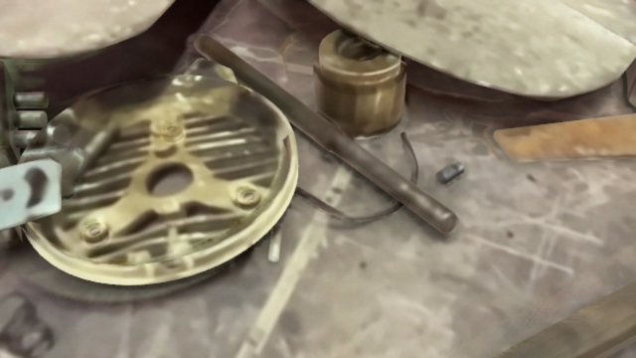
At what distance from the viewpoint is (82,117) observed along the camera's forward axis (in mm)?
331

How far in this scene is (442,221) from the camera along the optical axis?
0.27m

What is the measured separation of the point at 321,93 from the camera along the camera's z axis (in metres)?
0.32

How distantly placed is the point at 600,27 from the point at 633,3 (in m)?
0.04

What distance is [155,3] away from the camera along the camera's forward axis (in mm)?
304

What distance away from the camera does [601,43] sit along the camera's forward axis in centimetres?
32.0

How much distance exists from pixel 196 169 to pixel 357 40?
0.318 feet

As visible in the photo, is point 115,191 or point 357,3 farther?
point 357,3

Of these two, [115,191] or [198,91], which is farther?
[198,91]

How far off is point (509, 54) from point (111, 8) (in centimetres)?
17.8

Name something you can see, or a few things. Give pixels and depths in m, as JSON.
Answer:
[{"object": "flat orange-tan strip", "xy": [558, 141], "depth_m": 0.317}, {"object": "white stub", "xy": [276, 246], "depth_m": 0.275}, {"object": "thin dark wire", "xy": [308, 195], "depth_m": 0.296}, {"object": "small capacitor", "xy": [442, 174], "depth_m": 0.299}]

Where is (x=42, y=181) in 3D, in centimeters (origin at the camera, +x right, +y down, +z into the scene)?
(-10.8, 0.1, 26.7)

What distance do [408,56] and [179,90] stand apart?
118mm

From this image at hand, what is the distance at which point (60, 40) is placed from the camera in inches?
10.69

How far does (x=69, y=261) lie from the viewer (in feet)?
0.85

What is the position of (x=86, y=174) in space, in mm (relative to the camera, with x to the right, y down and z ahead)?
(-105, -2, 309)

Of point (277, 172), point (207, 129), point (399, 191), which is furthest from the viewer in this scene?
point (207, 129)

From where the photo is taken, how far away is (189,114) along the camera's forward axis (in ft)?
1.11
